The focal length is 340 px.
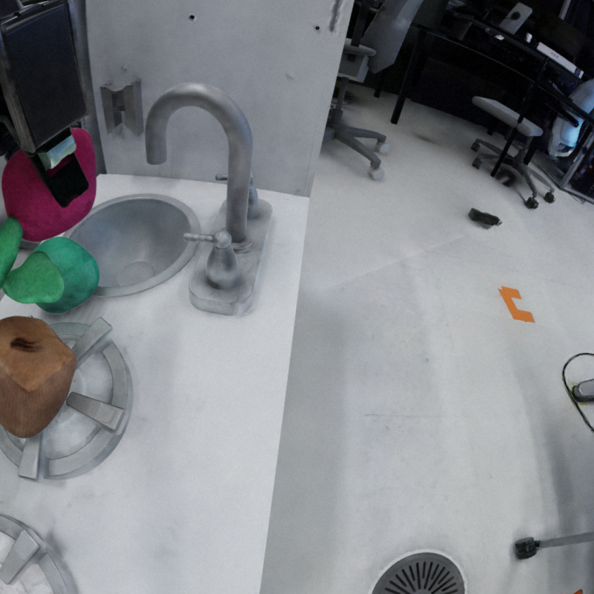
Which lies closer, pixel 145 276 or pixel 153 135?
pixel 153 135

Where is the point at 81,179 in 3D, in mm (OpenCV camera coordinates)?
(-116, -65, 149)

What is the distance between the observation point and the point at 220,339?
10.58 inches

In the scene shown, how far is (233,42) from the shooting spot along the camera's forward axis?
0.270 metres

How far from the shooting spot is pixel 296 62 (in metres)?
0.286

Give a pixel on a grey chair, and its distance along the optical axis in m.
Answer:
(392,14), 0.960 m

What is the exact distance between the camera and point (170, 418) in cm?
22.0

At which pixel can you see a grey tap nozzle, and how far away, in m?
(219, 107), 0.214 m

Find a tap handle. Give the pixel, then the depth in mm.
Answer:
(223, 258), 261 mm

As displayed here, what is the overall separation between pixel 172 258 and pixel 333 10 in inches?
12.86

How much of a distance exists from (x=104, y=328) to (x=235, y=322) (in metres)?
0.110

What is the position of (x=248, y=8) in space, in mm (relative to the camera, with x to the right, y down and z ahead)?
(-46, -284, 241)

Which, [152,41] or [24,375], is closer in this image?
[24,375]

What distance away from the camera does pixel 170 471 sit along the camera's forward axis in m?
0.196

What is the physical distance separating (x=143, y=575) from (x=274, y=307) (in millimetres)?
241

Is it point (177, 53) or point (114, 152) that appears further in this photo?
point (114, 152)

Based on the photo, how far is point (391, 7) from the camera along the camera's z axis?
94.1 cm

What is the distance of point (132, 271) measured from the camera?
37.4 centimetres

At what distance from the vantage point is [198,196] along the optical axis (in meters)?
0.388

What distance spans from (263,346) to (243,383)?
37 millimetres
